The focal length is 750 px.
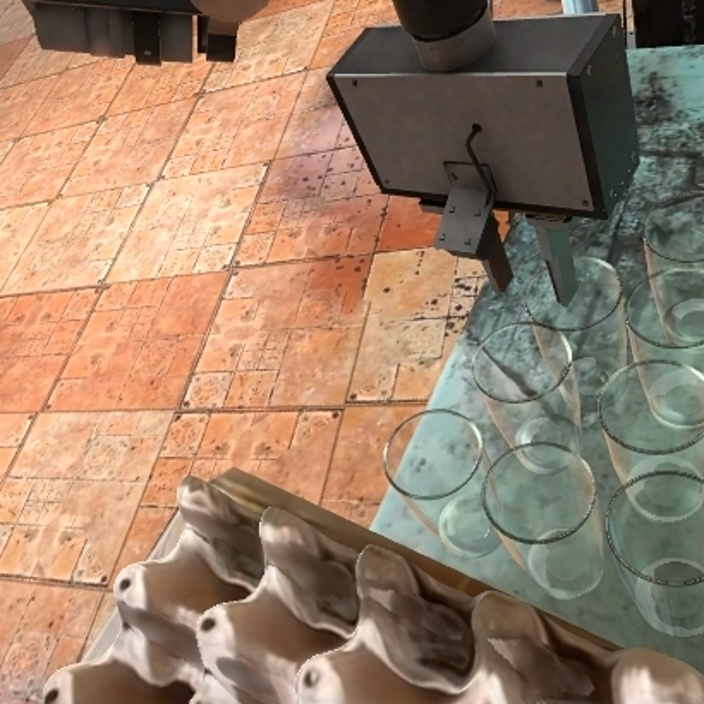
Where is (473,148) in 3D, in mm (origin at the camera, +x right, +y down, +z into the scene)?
(61, -102, 382)

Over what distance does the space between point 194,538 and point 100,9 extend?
0.41m

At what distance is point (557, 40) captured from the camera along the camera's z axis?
0.34 metres

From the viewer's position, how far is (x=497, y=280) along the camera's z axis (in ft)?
1.61

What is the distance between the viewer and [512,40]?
0.35m

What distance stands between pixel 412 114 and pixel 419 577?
23.4 cm

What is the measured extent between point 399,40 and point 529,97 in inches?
3.58

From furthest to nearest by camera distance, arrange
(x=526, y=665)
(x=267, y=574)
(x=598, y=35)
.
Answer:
(x=598, y=35), (x=267, y=574), (x=526, y=665)

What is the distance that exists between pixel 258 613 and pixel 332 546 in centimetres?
3.7

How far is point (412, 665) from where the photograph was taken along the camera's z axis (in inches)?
10.71

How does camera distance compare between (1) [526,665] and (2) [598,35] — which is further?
(2) [598,35]

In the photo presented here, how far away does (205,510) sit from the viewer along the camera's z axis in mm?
315

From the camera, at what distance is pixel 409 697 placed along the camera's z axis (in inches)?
10.22

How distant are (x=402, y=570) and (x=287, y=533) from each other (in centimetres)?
5.0

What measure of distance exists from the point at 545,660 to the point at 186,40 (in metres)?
0.50

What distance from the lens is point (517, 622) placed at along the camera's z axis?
0.771 feet

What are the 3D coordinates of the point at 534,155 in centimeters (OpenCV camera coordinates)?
(8.7, -9.4, 36.3)

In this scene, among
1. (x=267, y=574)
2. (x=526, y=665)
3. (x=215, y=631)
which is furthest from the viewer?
(x=267, y=574)

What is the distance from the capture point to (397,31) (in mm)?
398

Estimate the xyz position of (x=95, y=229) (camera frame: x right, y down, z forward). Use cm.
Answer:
(-72.1, -34.3, 211.9)

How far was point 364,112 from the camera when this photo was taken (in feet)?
1.33

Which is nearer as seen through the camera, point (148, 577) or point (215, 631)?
point (215, 631)
